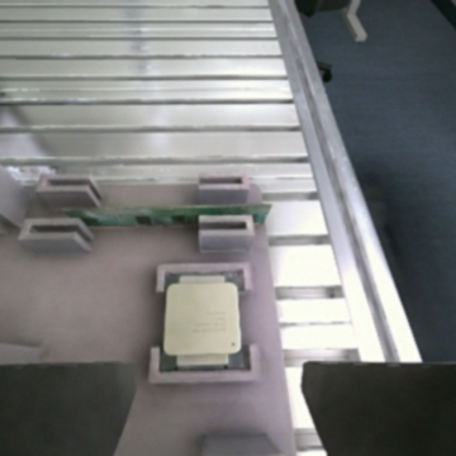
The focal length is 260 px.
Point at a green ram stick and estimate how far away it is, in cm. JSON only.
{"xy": [179, 214], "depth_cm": 17.6}
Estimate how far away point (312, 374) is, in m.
0.082
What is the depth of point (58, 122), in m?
0.255
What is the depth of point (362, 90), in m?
1.598
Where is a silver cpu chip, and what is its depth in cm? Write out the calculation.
Pixel: (185, 342)
Endpoints: (202, 273), (202, 368)
Size in pixels = 368 - 273 = 95 px
True size ≈ 5.2 cm
Depth = focal length × true size / size in pixels = 260 × 5.2 / 95 = 14.2 cm
